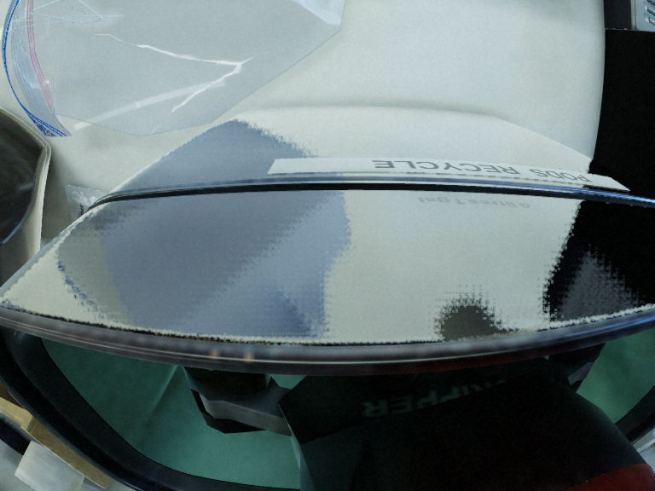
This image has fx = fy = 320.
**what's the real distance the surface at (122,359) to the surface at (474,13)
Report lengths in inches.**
11.2 inches.

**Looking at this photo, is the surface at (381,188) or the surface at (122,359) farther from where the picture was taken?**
The surface at (122,359).

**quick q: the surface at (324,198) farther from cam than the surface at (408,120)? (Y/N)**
N.

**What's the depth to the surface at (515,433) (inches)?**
1.3 inches.

